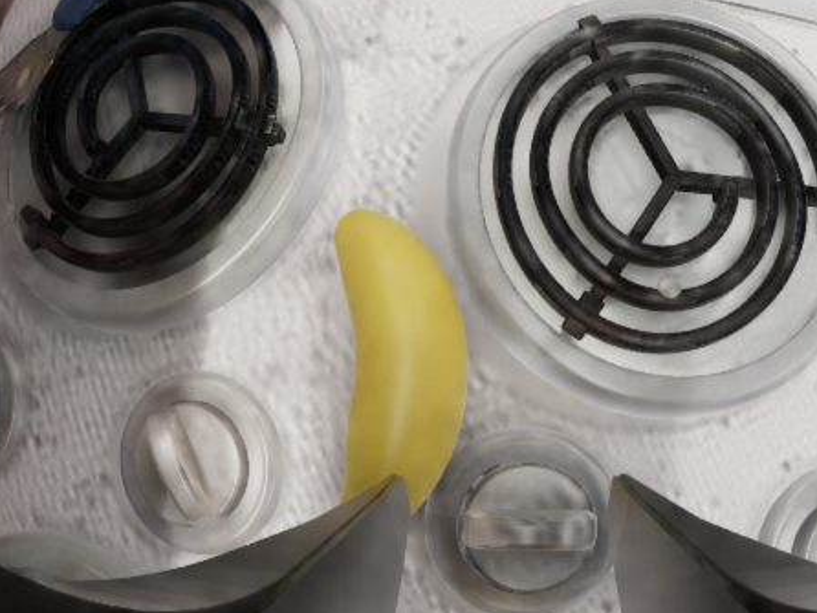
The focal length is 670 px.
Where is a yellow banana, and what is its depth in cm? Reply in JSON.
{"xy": [400, 322], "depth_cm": 15.4}
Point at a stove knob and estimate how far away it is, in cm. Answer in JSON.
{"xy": [533, 500], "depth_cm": 16.5}
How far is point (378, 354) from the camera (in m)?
0.153
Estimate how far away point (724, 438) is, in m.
0.180
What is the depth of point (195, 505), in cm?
15.6
